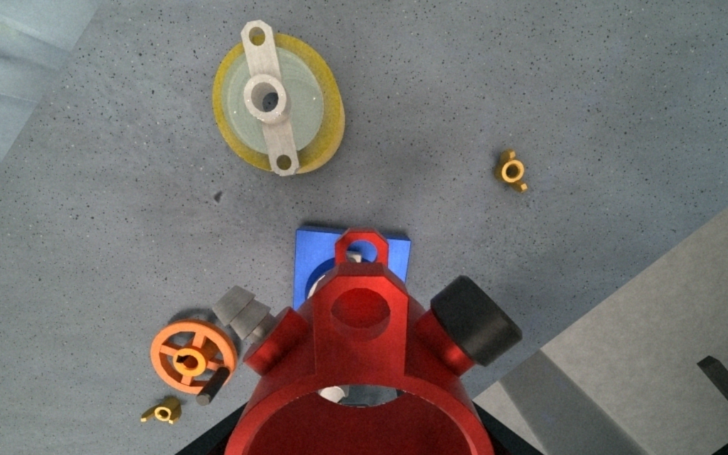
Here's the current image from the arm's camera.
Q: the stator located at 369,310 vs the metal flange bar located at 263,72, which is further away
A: Looks like the metal flange bar.
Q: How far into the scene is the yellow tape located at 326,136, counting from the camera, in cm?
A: I'd estimate 20 cm.
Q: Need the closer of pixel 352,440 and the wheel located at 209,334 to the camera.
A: I'd say pixel 352,440.
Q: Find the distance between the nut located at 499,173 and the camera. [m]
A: That's 0.23 m.
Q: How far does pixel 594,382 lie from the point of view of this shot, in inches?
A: Pixel 594,382 sits about 46 in away.
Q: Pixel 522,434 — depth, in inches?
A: 49 in or so.
